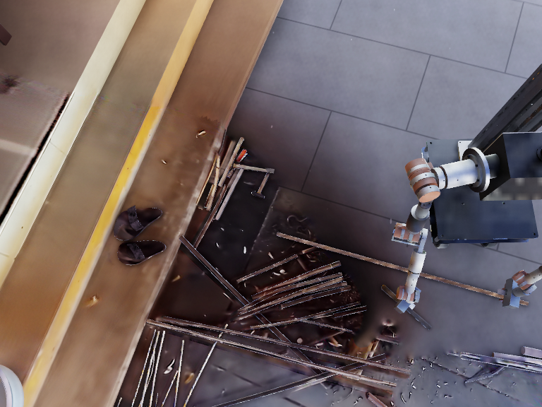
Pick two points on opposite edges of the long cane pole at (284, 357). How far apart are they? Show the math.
True span ≈ 134.9 cm
Edge pixels: (146, 321), (395, 386)
Span in the image = √((395 − 146)² + (386 − 321)²) = 257 px
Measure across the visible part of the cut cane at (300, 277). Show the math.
True span ≈ 52.5 cm
Edge pixels: (251, 297), (340, 262)
Span in the image = √((340 − 251)² + (297 − 262)²) = 96 px
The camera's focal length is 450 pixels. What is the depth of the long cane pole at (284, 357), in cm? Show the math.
Depth = focal length × true span / span in the image = 450 × 134.9 / 257 = 236.2 cm
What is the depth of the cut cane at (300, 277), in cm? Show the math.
Depth = focal length × true span / span in the image = 450 × 52.5 / 96 = 246.1 cm
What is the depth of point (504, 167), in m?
1.67
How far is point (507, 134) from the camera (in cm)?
167.1
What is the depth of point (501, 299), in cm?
234.7
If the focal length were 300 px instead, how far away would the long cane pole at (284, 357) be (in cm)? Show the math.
Depth = focal length × true span / span in the image = 300 × 134.9 / 257 = 157.5 cm
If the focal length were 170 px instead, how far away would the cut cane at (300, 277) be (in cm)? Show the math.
Depth = focal length × true span / span in the image = 170 × 52.5 / 96 = 93.0 cm
